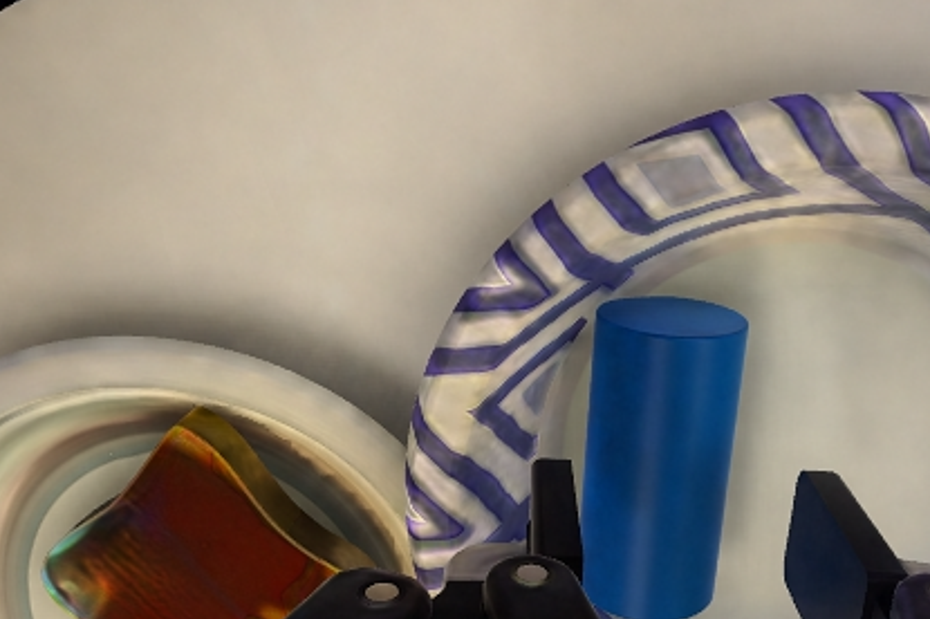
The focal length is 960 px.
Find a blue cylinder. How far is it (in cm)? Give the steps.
Pixel: (668, 404)
Edge pixels: (584, 449), (730, 468)
Apparent span = √((730 − 584)² + (468 − 449)²) = 147 px
True span ≈ 2.8 cm
Distance = focal length × true span / apparent span = 960 × 2.8 / 147 = 18.3 cm
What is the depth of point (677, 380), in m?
0.174
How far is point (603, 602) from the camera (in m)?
0.195
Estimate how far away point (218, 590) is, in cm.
21.7
